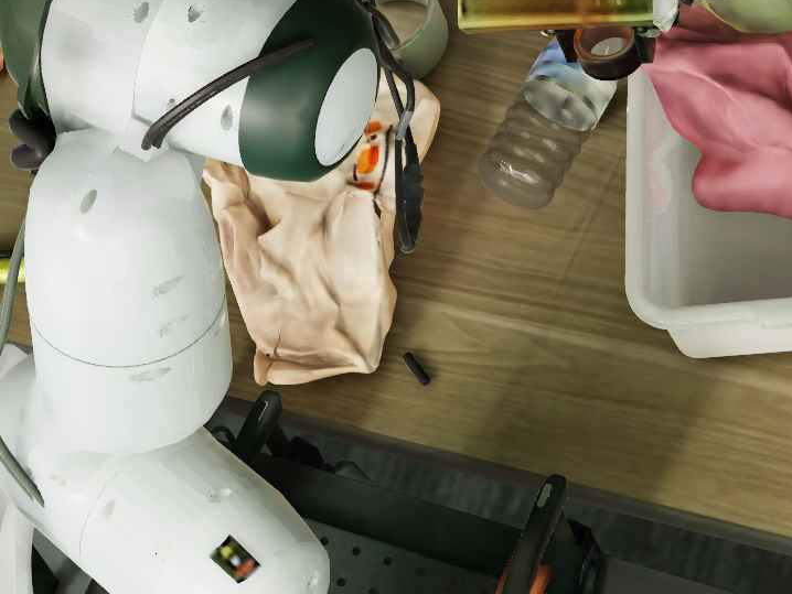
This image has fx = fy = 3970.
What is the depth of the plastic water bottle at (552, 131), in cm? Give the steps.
Physical span ≈ 6.0 cm
Endpoints: (509, 106), (581, 148)
Span in pixels = √((581 − 509)² + (148 − 106)²) = 83 px
Distance from the camera = focal length × physical span / span in pixels = 3970 × 6.0 / 83 = 287.0 cm
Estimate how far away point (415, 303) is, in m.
2.889
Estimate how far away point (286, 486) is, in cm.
280.2
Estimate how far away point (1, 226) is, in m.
2.992
